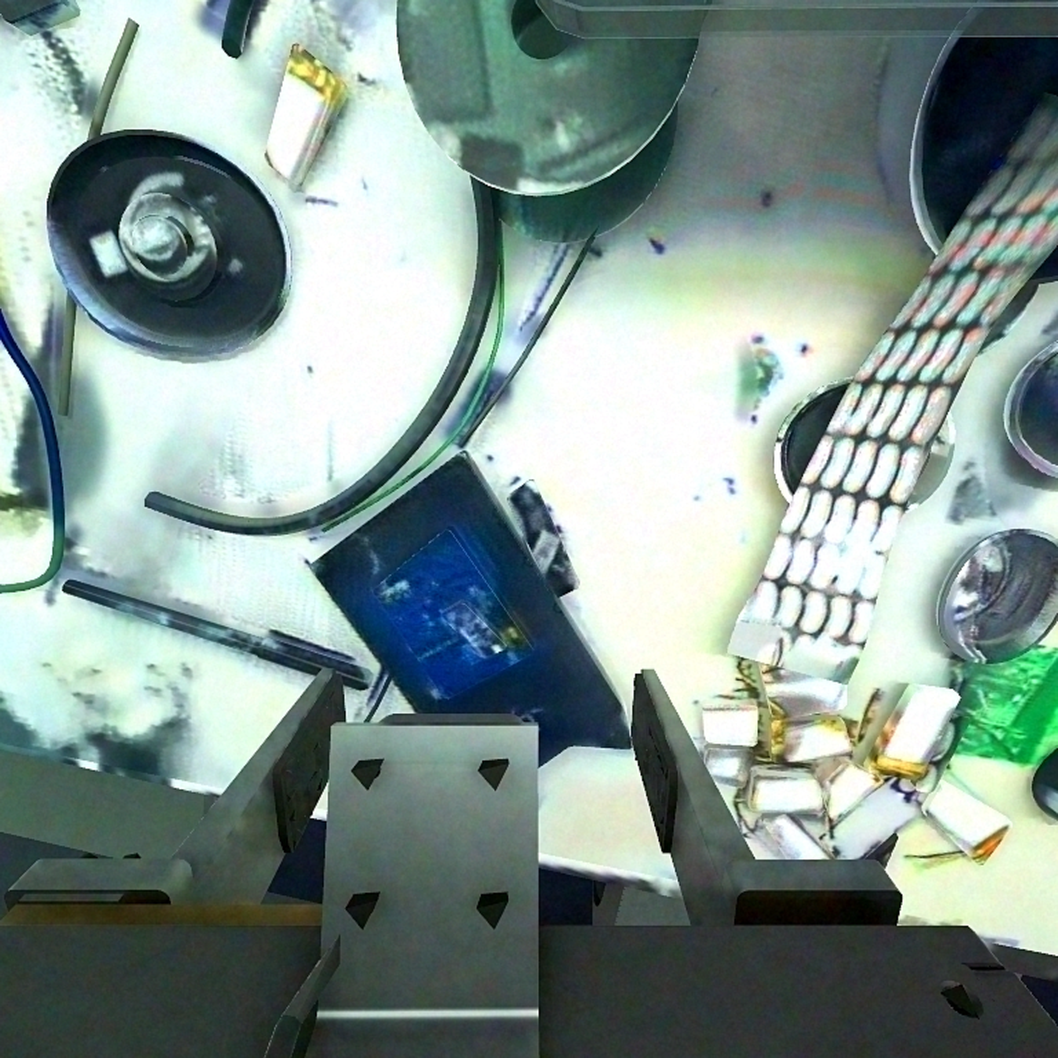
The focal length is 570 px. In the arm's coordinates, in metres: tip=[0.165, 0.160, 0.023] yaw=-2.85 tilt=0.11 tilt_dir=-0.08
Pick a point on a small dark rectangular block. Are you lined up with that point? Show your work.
Small dark rectangular block: pixel (526, 499)
Where the gripper would land: (514, 622)
Gap right in the picture ≈ 0.004 m
Gap up in the picture ≈ 0.050 m
Picture right, in the arm's axes = (cos(yaw), sin(yaw)) = (cos(-2.85), sin(-2.85)) = (-0.958, -0.287)
Picture up, in the arm's axes = (-sin(yaw), cos(yaw)) = (0.287, -0.958)
Move = gap right × picture right + gap up × picture up = 0.004 × (-0.958, -0.287) + 0.050 × (0.287, -0.958) = (0.011, -0.049) m
Target = tip + move = (0.165, 0.160) + (0.011, -0.049) = (0.176, 0.111) m
Length of the move = √(0.011² + (-0.049)²) = 0.050 m
Lined up (within 0.02 m)? 0.050 ≥ 0.02, so no
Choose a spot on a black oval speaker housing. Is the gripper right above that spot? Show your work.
Black oval speaker housing: pixel (167, 285)
Where the gripper would land: (514, 622)
Gap right in the picture ≈ -0.139 m
Gap up in the picture ≈ 0.134 m
Picture right, in the arm's axes = (cos(yaw), sin(yaw)) = (cos(-2.85), sin(-2.85)) = (-0.958, -0.287)
Picture up, in the arm's axes = (-sin(yaw), cos(yaw)) = (0.287, -0.958)
Move = gap right × picture right + gap up × picture up = -0.139 × (-0.958, -0.287) + 0.134 × (0.287, -0.958) = (0.172, -0.088) m
Target = tip + move = (0.165, 0.160) + (0.172, -0.088) = (0.337, 0.072) m
Length of the move = √(0.172² + (-0.088)²) = 0.193 m
Lined up (within 0.02 m)? 0.193 ≥ 0.02, so no
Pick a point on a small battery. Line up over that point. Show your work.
Small battery: pixel (969, 818)
Where the gripper would land: (514, 622)
Gap right in the picture ≈ 0.201 m
Gap up in the picture ≈ -0.089 m
Picture right, in the arm's axes = (cos(yaw), sin(yaw)) = (cos(-2.85), sin(-2.85)) = (-0.958, -0.287)
Picture up, in the arm's axes = (-sin(yaw), cos(yaw)) = (0.287, -0.958)
Move = gap right × picture right + gap up × picture up = 0.201 × (-0.958, -0.287) + (-0.089) × (0.287, -0.958) = (-0.218, 0.028) m
Target = tip + move = (0.165, 0.160) + (-0.218, 0.028) = (-0.053, 0.188) m
Length of the move = √((-0.218)² + 0.028²) = 0.220 m
Already lined up (within 0.02 m)? 0.220 ≥ 0.02, so no
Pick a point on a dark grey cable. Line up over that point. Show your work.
Dark grey cable: pixel (436, 401)
Where the gripper would land: (514, 622)
Gap right in the picture ≈ -0.033 m
Gap up in the picture ≈ 0.089 m
Picture right, in the arm's axes = (cos(yaw), sin(yaw)) = (cos(-2.85), sin(-2.85)) = (-0.958, -0.287)
Picture up, in the arm's axes = (-sin(yaw), cos(yaw)) = (0.287, -0.958)
Move = gap right × picture right + gap up × picture up = -0.033 × (-0.958, -0.287) + 0.089 × (0.287, -0.958) = (0.057, -0.076) m
Target = tip + move = (0.165, 0.160) + (0.057, -0.076) = (0.222, 0.084) m
Length of the move = √(0.057² + (-0.076)²) = 0.095 m
Already lined up (within 0.02 m)? 0.095 ≥ 0.02, so no
